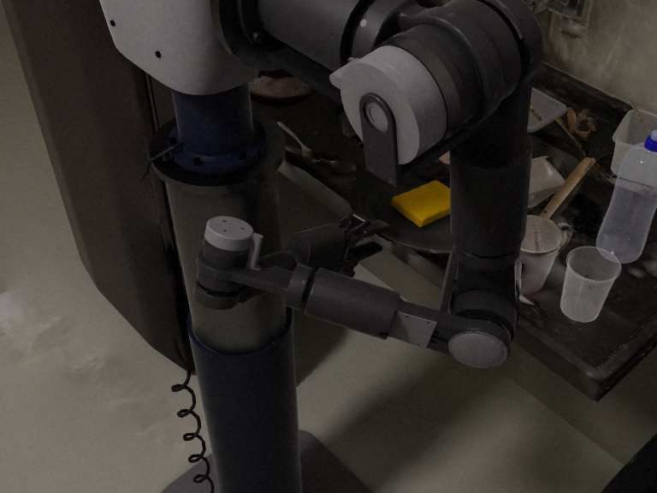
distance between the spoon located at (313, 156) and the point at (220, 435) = 0.54m
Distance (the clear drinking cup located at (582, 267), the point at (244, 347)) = 0.54m
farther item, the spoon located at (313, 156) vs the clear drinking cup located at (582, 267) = the spoon
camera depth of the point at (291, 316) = 1.34m
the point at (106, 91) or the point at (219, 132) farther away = the point at (106, 91)
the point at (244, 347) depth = 1.27m
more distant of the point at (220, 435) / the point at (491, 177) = the point at (220, 435)
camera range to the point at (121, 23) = 0.92m
